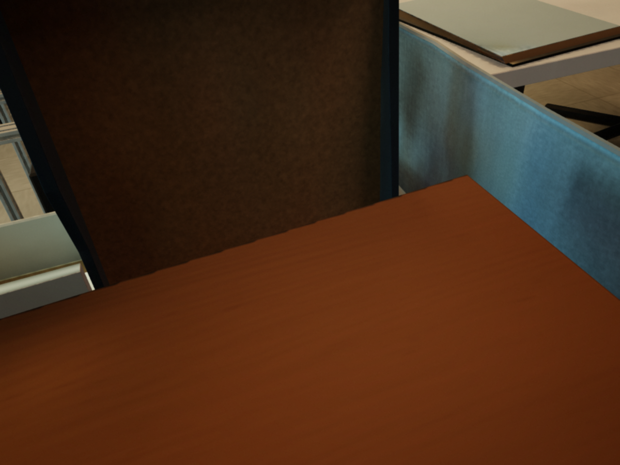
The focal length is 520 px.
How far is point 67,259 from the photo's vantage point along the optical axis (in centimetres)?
80.6

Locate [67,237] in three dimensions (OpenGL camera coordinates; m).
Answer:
(-0.369, -0.007, -0.785)

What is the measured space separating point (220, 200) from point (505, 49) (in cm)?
42.2

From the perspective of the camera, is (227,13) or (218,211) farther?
(218,211)

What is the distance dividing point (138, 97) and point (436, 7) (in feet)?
1.924

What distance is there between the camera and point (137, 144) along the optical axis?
0.488m

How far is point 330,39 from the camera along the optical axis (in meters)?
0.496

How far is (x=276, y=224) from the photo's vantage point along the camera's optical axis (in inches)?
23.51

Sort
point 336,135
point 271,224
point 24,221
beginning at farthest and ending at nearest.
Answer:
point 24,221 > point 271,224 > point 336,135

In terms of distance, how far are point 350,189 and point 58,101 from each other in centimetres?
31.6

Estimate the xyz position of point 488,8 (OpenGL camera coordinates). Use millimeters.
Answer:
(285, 358, -826)

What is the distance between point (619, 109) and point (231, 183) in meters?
2.097

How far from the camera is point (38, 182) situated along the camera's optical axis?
3.572ft

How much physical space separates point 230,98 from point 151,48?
0.083 metres

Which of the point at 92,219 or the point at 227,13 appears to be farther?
the point at 92,219

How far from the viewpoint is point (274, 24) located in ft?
1.541

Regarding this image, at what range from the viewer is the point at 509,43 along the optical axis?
689 mm

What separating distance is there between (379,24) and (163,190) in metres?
0.269

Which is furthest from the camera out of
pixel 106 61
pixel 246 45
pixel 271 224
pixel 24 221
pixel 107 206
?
pixel 24 221

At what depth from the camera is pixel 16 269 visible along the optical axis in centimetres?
78.6

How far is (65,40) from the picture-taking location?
1.376 ft

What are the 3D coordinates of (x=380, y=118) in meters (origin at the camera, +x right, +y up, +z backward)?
(0.077, 0.124, -0.567)
